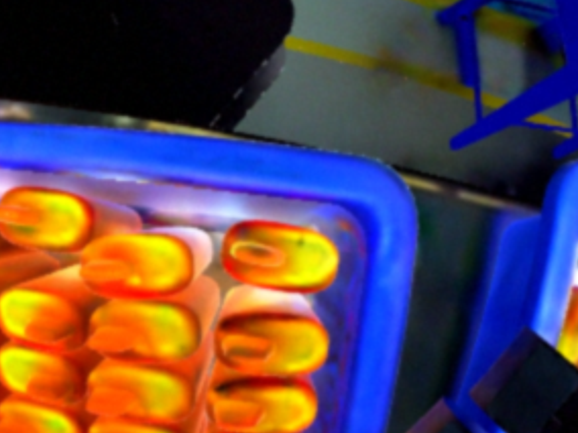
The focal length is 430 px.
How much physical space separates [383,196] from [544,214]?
0.256 ft

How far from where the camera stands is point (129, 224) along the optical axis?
0.187 m

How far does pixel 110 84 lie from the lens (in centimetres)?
60.3

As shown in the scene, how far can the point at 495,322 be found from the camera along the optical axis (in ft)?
0.695

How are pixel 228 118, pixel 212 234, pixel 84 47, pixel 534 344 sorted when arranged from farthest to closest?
pixel 228 118 → pixel 84 47 → pixel 212 234 → pixel 534 344

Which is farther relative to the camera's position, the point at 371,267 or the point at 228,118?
the point at 228,118

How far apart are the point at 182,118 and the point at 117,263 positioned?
1.688ft

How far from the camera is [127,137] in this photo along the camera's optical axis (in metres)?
0.139

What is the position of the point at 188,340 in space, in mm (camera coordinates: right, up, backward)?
(-35, -43, -144)

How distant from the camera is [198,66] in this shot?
61.5cm

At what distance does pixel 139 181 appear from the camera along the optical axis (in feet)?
0.466

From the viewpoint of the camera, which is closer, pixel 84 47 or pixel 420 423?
pixel 420 423

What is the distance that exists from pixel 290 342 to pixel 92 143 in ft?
0.320

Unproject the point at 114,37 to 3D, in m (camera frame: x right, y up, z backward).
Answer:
(-0.266, 0.280, -0.593)

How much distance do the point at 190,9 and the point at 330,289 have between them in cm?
58.8

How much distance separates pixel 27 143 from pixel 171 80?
0.516m

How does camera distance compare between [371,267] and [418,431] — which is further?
[371,267]

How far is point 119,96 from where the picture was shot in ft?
1.982

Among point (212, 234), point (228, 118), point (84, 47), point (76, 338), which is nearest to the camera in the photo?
point (76, 338)

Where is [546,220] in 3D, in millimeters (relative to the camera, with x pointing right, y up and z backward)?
(108, -2, -159)

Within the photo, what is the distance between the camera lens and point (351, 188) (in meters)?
0.144

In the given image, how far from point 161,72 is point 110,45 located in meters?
0.095

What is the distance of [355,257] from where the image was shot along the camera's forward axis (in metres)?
0.159
